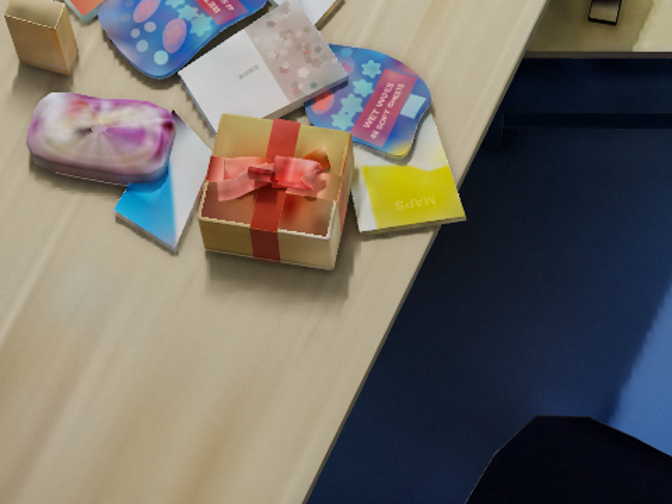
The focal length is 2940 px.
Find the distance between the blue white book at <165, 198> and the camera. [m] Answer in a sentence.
It's roughly 4.5 meters from the lens.

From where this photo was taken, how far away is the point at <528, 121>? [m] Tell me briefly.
About 5.2 meters.

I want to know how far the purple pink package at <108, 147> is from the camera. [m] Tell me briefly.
4.4 meters.

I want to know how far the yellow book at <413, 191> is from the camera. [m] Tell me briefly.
Roughly 4.4 meters from the viewpoint.

